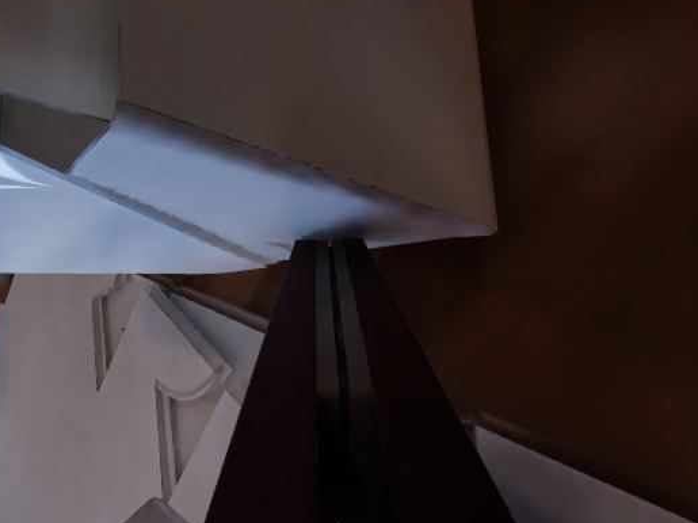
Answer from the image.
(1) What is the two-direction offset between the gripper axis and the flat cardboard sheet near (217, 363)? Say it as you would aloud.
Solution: Left: forty millimetres / down: fifty-eight millimetres
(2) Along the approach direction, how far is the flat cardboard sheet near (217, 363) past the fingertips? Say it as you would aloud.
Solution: Forty-three millimetres
